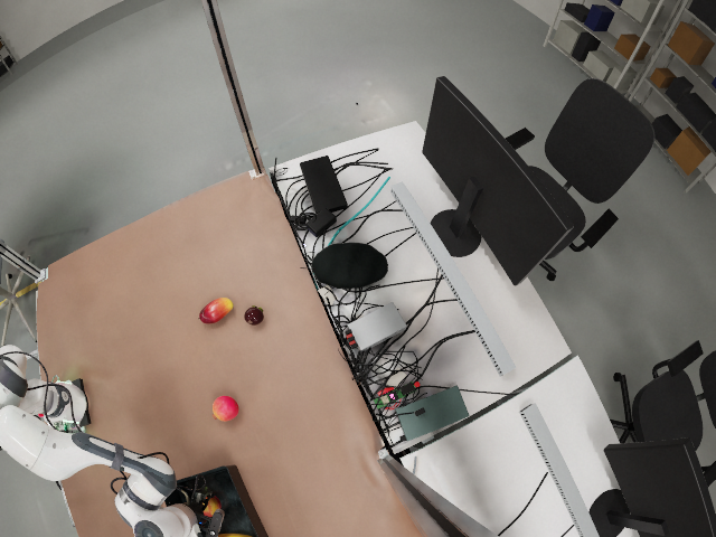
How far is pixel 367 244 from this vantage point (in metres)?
1.249

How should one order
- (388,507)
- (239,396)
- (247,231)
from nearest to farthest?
(388,507)
(239,396)
(247,231)

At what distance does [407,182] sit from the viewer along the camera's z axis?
1.404 metres

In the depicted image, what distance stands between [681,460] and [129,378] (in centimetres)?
164.0

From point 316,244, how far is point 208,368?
22.20 inches

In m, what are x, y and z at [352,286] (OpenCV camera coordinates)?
(-0.016, 0.060, 1.196)

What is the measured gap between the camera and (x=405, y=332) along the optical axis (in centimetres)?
114.5

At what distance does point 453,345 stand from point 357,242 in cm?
48.6

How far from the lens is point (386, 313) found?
3.718 ft

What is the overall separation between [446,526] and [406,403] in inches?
32.53

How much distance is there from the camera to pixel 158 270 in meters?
1.227

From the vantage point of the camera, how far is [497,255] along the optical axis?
110.4 centimetres

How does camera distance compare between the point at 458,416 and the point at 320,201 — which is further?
the point at 320,201

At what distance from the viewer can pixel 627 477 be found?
2.446 feet

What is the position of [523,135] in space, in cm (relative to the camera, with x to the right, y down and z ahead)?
(81.3, -65.3, 159.6)

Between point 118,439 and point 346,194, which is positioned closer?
point 118,439

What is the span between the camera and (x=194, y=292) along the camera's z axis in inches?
46.91
